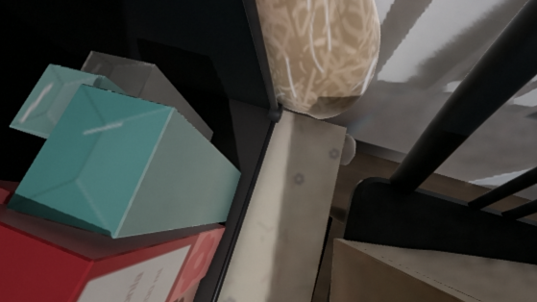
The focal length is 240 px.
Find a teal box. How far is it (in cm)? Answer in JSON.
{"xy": [128, 150], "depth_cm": 10.3}
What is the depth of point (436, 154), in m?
0.232
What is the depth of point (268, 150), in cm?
32.4
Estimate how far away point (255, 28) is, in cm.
17.9
